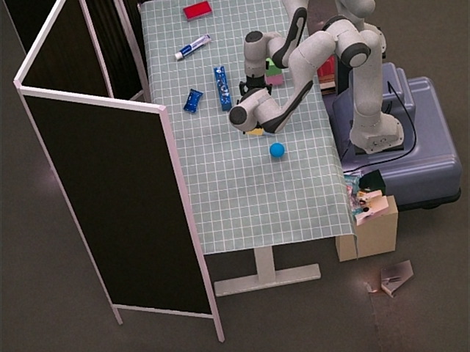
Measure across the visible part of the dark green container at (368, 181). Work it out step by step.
Actual size ≈ 11.2 cm
Edges: (359, 180), (384, 183)
Size in pixels = √((384 - 359)² + (183 - 180)²) = 25 px
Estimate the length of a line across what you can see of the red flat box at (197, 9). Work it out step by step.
Actual size ≈ 12.5 cm
Edges: (184, 14), (209, 6)
Size in pixels = √((209 - 184)² + (14 - 6)²) = 26 px
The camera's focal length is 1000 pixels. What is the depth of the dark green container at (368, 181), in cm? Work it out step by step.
Distance = focal length × actual size / size in pixels = 1000 × 11.2 / 25 = 448.0 cm
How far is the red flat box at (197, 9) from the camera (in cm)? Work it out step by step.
Distance = focal length × actual size / size in pixels = 1000 × 12.5 / 26 = 480.8 cm
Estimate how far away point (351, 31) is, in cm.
359.4
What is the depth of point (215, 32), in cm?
459.9
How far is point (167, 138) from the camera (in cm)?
321.5
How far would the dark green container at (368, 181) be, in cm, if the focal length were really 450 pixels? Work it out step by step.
Distance = focal length × actual size / size in pixels = 450 × 11.2 / 25 = 201.6 cm
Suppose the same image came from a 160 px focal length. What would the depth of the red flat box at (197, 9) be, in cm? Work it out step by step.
Distance = focal length × actual size / size in pixels = 160 × 12.5 / 26 = 76.9 cm
